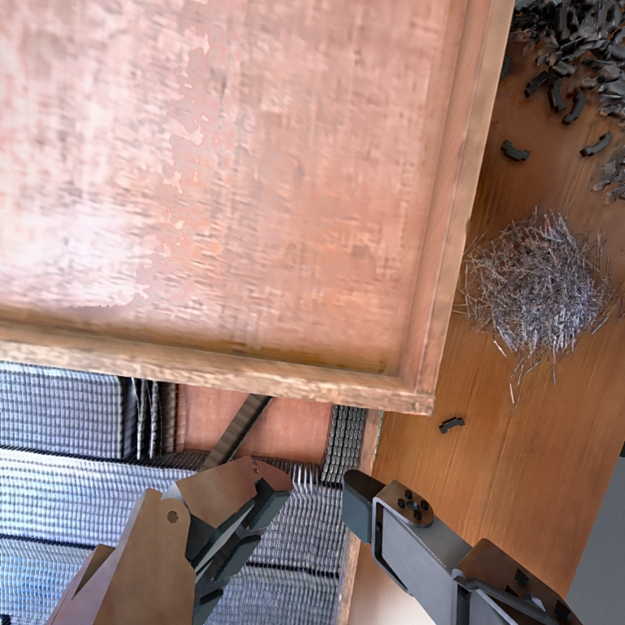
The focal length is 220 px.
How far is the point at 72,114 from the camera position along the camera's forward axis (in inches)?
4.41

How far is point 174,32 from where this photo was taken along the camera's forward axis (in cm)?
10.7

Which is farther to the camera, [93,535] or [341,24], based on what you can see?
[93,535]

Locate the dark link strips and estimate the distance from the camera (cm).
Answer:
(166, 439), 18.2 cm

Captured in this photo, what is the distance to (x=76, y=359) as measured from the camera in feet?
0.336

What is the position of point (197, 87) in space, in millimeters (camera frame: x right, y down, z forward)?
(-59, -114, 109)

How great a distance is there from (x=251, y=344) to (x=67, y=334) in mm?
102

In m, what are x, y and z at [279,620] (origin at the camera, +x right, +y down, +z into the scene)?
(-0.029, 0.270, 0.189)

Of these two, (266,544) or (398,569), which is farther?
(266,544)

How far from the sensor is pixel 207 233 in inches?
4.60

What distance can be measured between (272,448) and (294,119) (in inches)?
9.30

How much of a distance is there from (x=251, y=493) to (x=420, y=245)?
0.153m

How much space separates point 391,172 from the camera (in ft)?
0.366

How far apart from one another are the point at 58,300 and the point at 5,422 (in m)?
0.148

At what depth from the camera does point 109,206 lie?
0.117 meters

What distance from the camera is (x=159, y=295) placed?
121 mm

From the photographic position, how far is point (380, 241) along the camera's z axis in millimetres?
115

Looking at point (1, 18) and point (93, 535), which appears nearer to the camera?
point (1, 18)

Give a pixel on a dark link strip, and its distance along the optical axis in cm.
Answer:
(331, 421), 17.2 cm
